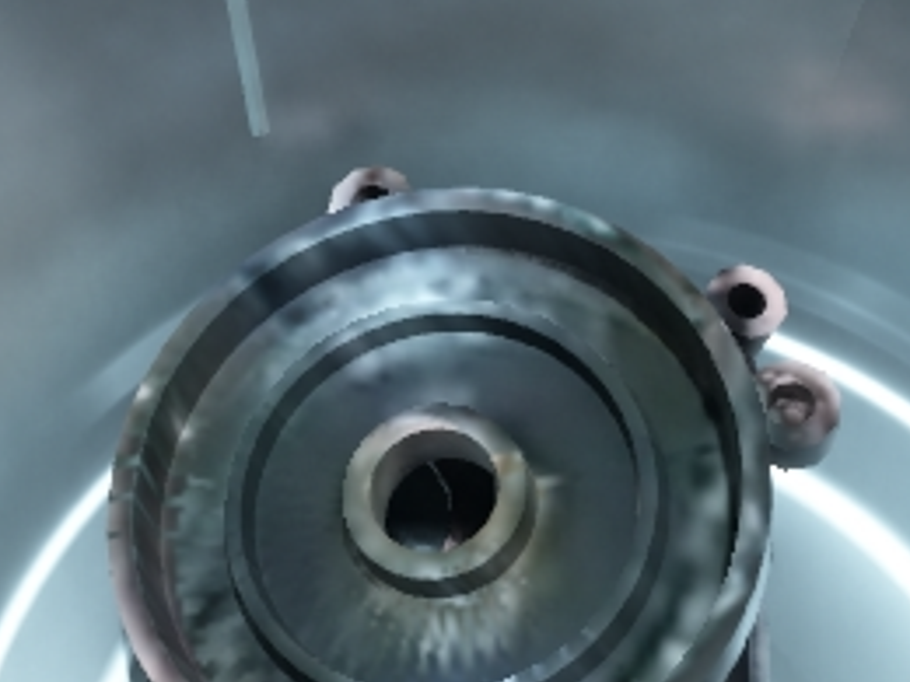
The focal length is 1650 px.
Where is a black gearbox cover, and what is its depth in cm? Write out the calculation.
Position in the image: (376, 341)
Edges: (116, 459), (744, 641)
Size in the image = √((744 − 116)² + (641 − 459)²) = 654 px
True size ≈ 5.7 cm
Distance = focal length × true size / size in the image = 1650 × 5.7 / 654 = 14.4 cm
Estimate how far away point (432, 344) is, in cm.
15.5
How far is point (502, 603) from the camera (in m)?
0.143
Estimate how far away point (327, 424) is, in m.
0.154
